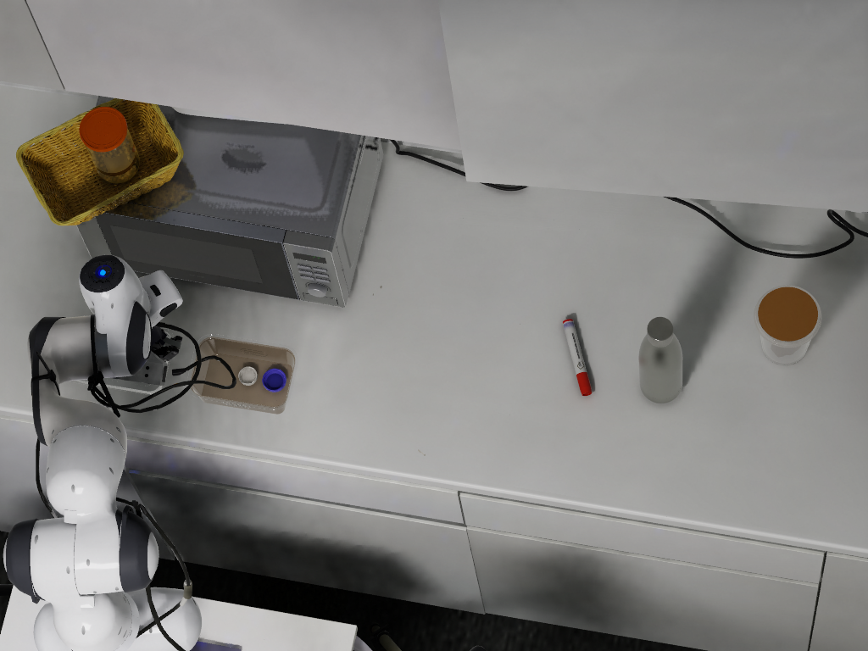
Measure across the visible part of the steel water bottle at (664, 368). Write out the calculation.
Actual size ≈ 6.8 cm
Opposite edges: (639, 368), (682, 368)
Size in pixels = 682 − 639 = 43 px
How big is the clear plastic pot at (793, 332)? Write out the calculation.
Actual size ≈ 10.2 cm
Opposite edges: (759, 333), (821, 313)
Size in pixels = √((821 − 759)² + (333 − 313)²) = 65 px
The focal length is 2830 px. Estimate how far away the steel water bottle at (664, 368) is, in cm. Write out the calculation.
Depth = focal length × actual size ÷ size in pixels = 2830 × 6.8 ÷ 43 = 447.5 cm
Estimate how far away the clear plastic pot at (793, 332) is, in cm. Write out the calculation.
Depth = focal length × actual size ÷ size in pixels = 2830 × 10.2 ÷ 65 = 444.1 cm
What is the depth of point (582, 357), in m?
4.620
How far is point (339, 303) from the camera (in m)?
4.659
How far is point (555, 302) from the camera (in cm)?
467.2
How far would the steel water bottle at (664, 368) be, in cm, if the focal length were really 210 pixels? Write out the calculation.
Depth = focal length × actual size ÷ size in pixels = 210 × 6.8 ÷ 43 = 33.2 cm
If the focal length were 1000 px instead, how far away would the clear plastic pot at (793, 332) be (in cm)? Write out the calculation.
Depth = focal length × actual size ÷ size in pixels = 1000 × 10.2 ÷ 65 = 156.9 cm
